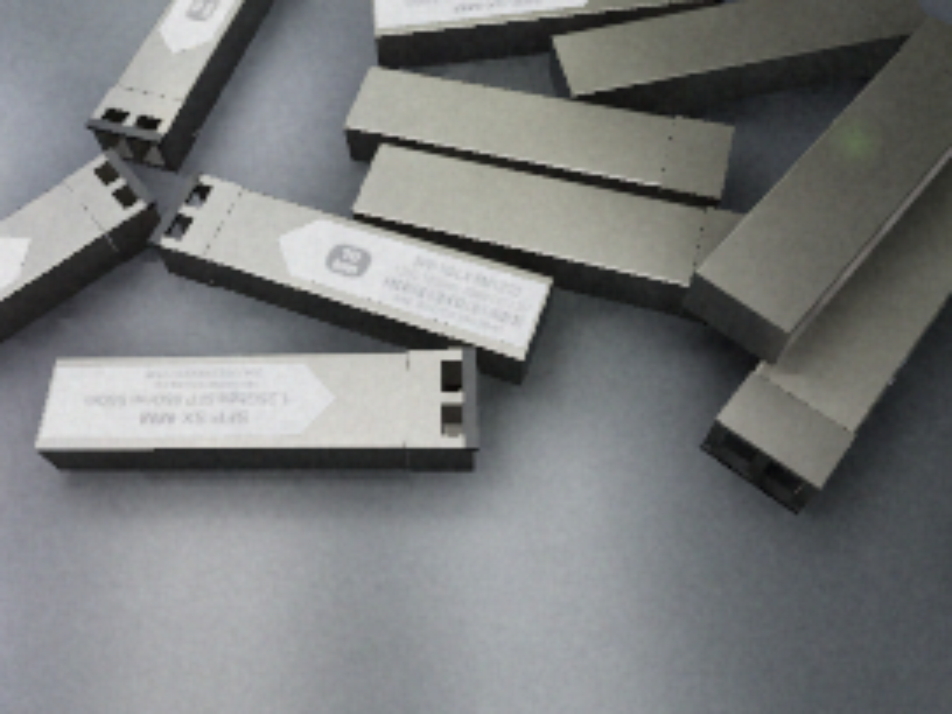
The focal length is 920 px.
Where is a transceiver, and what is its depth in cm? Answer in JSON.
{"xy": [659, 50], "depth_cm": 14.4}
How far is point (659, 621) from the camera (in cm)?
10.9
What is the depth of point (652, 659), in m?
0.107
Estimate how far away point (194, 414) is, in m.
0.119
